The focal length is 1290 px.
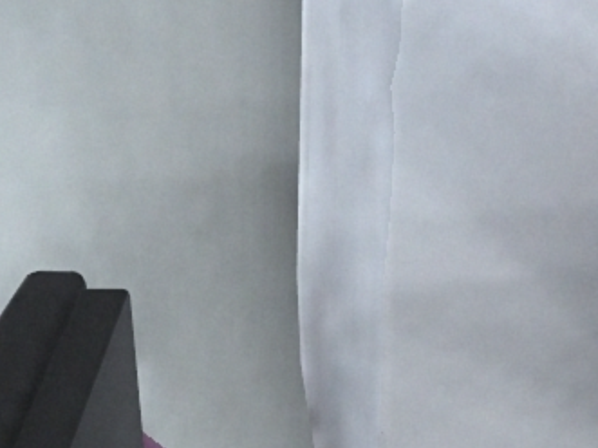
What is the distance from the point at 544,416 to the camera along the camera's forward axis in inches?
3.80

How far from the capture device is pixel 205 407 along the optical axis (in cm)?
13.2

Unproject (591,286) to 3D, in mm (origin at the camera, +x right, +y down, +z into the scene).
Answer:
(21, 5, 92)

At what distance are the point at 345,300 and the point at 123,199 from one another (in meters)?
0.035

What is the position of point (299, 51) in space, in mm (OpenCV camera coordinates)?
(0, -15, 114)

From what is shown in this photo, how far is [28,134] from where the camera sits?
115 mm

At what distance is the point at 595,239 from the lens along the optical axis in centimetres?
9.0

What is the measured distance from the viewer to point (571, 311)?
0.304 ft

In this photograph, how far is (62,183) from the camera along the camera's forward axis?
11.8 centimetres

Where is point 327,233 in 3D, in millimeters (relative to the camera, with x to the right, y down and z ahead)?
(2, 1, 90)

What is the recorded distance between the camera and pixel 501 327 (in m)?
0.093

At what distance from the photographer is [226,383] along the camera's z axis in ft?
0.428

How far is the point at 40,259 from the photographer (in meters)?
0.122

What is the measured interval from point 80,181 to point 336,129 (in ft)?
0.128
